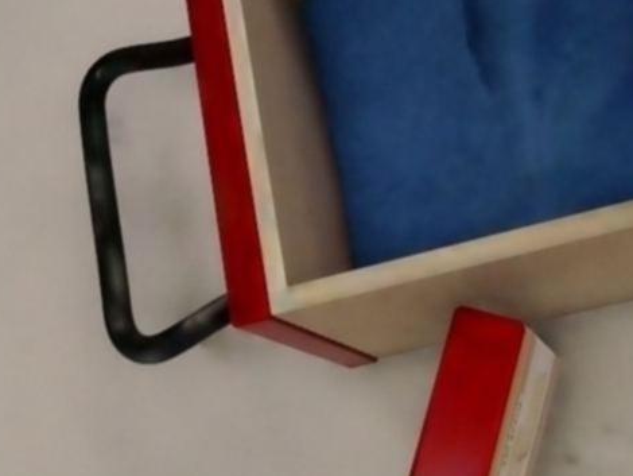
What's the depth to pixel [164, 130], in metres? Tell me briefly.

The depth is 0.350m.

Is pixel [481, 205] more than 0.17m from where the picture was taken? True or false?

True

How far off is pixel [406, 358] from whoever took this picture, in metres? Tell me briefly.

Its depth is about 0.301m.

Looking at this photo, what's the depth of pixel [194, 22], in metres? Tell me briefly.

Maybe 0.248m.

Which is further off, pixel [76, 108] or pixel [245, 85]? Tell me briefly.

pixel [76, 108]

Give me the depth of pixel [624, 113]. (in metres) Tell me briefly.

It's about 0.241m away.

Judging from the image, how far is pixel [624, 113] from pixel [245, 85], in metres? Tell me briefly.

That's roughly 0.094m.

